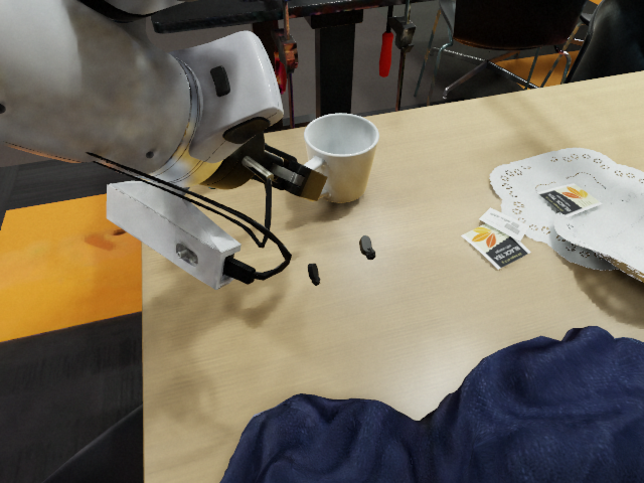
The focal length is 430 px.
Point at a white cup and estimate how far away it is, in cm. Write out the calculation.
Pixel: (326, 135)
Endpoints: (341, 113), (341, 203)
Apparent span = 203 - 113 = 90 px
True span ≈ 11.9 cm
Distance = focal length × true span / apparent span = 430 × 11.9 / 90 = 56.9 cm
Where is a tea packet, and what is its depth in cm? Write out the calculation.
Pixel: (499, 246)
Endpoints: (477, 227), (515, 260)
Apparent span = √((515 - 477)² + (260 - 227)²) = 50 px
True span ≈ 6.2 cm
Distance = focal length × true span / apparent span = 430 × 6.2 / 50 = 53.3 cm
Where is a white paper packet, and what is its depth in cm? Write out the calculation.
Pixel: (502, 220)
Endpoints: (485, 212), (524, 234)
Apparent span = √((524 - 485)² + (234 - 212)²) = 45 px
True span ≈ 5.6 cm
Distance = focal length × true span / apparent span = 430 × 5.6 / 45 = 53.5 cm
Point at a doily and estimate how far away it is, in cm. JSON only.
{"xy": [594, 231], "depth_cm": 54.8}
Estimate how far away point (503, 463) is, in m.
0.323
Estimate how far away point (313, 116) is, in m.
1.882
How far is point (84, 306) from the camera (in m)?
1.362
